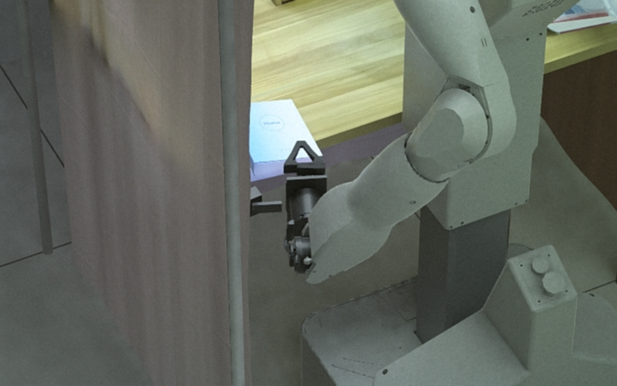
pixel [60, 383] vs pixel [334, 272] closest - Pixel [334, 272].
distance camera to pixel [64, 213] - 16.8 feet.
camera depth of pixel [505, 168] - 13.6 feet.
camera-to-pixel [55, 162] distance - 17.2 feet.
